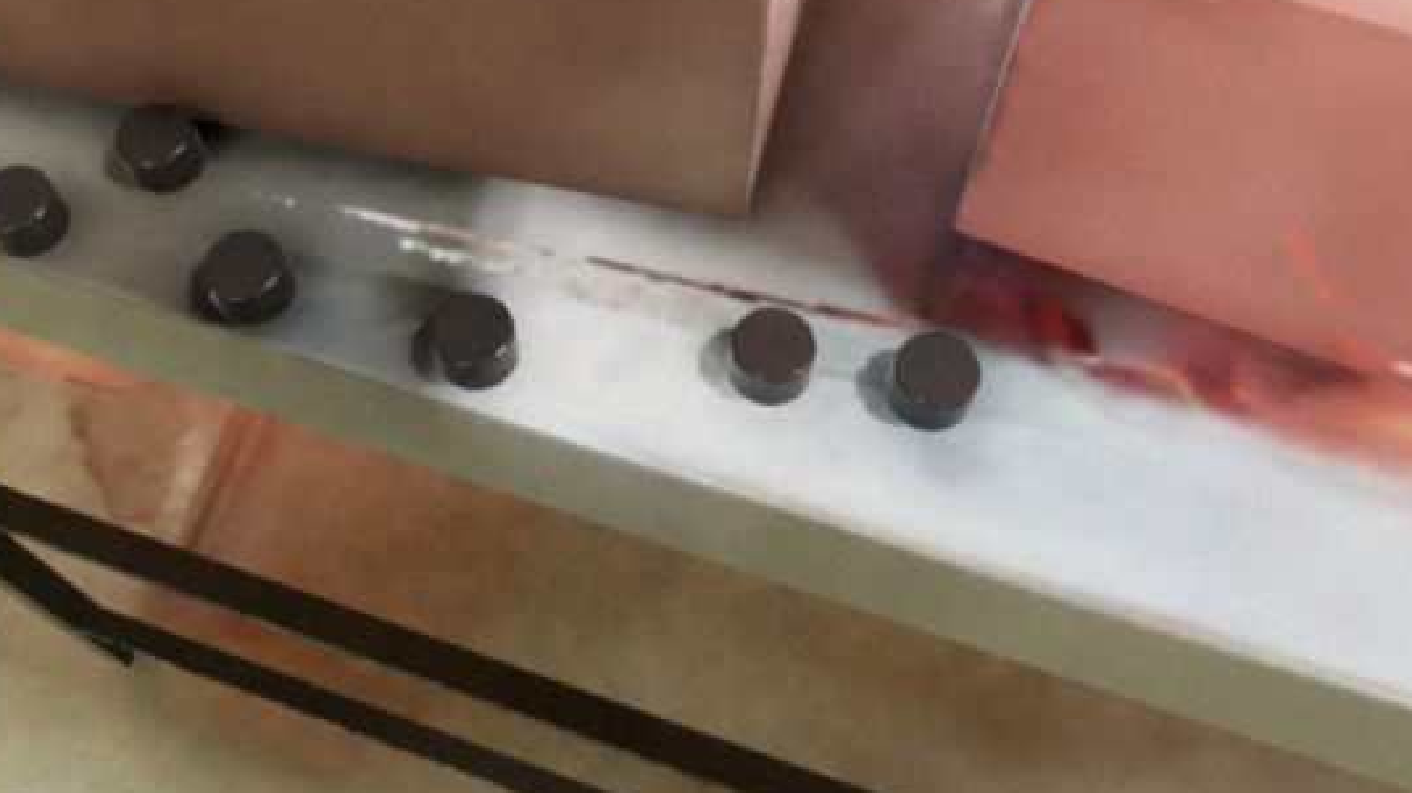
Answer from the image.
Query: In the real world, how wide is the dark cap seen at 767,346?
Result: Maybe 0.6 inches.
